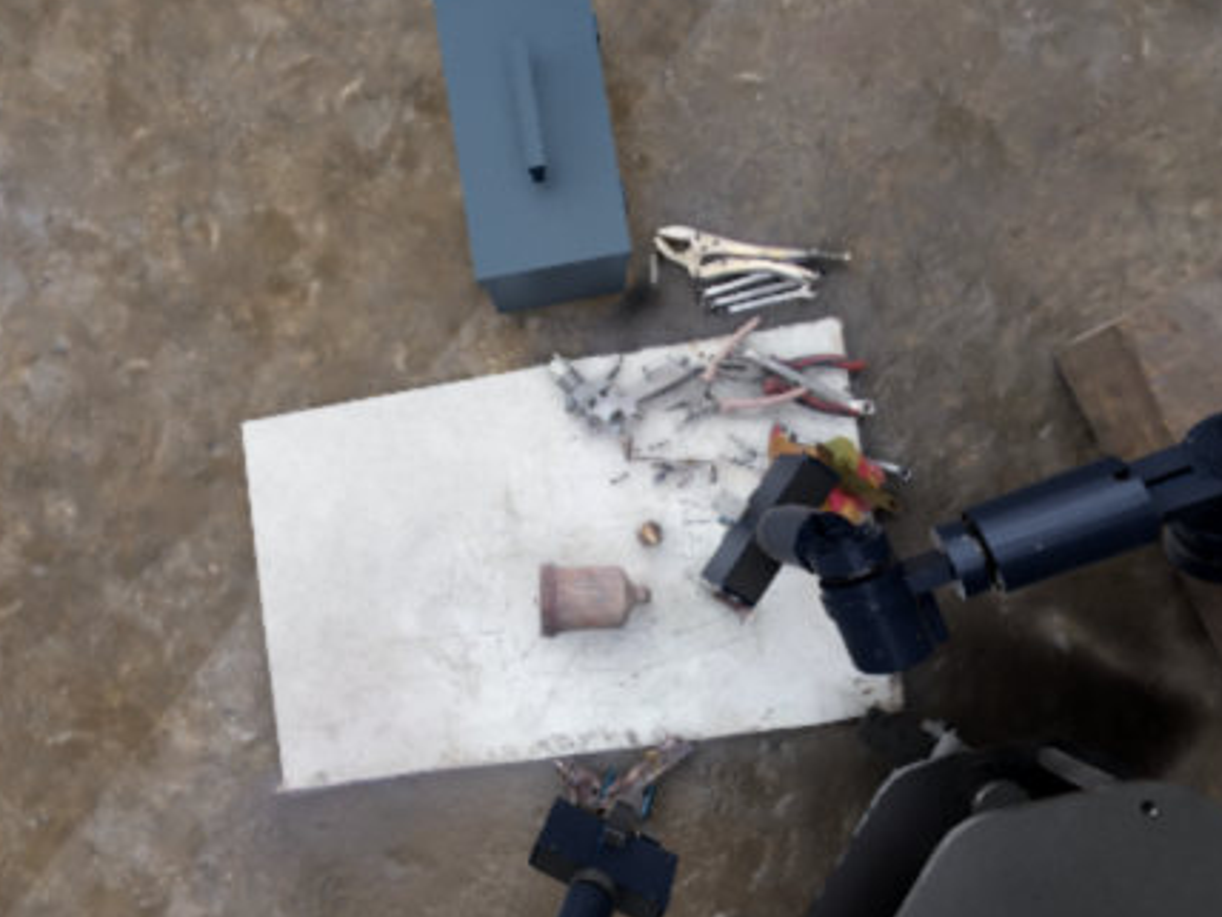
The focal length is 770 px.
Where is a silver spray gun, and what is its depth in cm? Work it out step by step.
Position in the image: (589, 395)
Opposite edges: (565, 409), (704, 370)
Apparent size = √((704 − 565)² + (409 − 370)²) = 144 px
True size ≈ 19.4 cm
Distance = focal length × true size ÷ apparent size = 770 × 19.4 ÷ 144 = 103.7 cm
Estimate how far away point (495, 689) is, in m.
1.047
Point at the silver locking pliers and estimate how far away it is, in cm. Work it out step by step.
Position in the image: (740, 261)
Opposite edges: (657, 248), (813, 272)
Apparent size = √((813 − 657)² + (272 − 248)²) = 158 px
True size ≈ 20.9 cm
Distance = focal length × true size ÷ apparent size = 770 × 20.9 ÷ 158 = 101.9 cm
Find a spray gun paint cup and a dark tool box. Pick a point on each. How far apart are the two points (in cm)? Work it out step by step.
Spray gun paint cup: at (586, 604), depth ≈ 95.4 cm
Dark tool box: at (546, 109), depth ≈ 91.9 cm
Difference in the image plane ≈ 59.9 cm
Depth difference = 95.4 − 91.9 = 3.5 cm
Distance = √(difference in the image plane² + depth difference²) = √(59.9² + 3.5²) = 60.0 cm
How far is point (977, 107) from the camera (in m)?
1.027
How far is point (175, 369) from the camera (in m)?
1.110
